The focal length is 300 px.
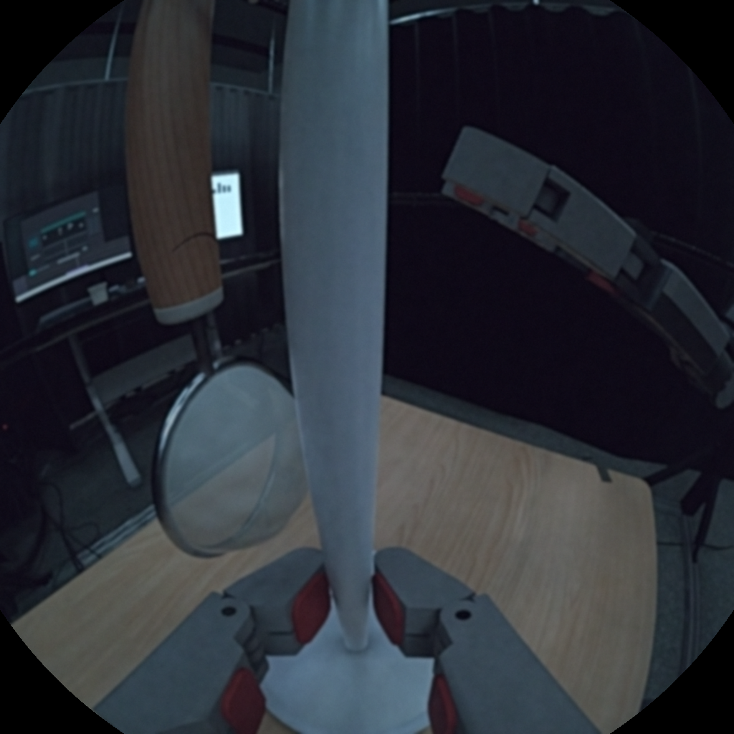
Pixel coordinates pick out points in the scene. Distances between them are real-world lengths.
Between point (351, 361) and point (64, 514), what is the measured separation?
5.436 feet

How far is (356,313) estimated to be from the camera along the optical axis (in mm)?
49

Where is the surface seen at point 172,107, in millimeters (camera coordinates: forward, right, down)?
(35, -39, -51)

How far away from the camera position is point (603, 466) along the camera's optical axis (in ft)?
1.178

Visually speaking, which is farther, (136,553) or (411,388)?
(411,388)

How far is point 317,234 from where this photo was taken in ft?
0.139

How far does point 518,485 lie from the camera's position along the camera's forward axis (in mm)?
357

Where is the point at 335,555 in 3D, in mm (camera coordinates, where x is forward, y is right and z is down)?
(84, -10, 61)

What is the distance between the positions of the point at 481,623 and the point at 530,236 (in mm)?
285

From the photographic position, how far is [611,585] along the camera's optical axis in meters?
0.198

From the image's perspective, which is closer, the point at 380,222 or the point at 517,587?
the point at 380,222

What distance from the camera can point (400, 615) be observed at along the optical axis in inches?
3.43

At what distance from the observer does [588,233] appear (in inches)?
5.14

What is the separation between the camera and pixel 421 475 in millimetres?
387

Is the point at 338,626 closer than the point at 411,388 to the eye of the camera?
Yes

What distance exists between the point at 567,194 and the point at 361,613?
0.820 feet

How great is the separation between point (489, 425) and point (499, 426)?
0.053 metres
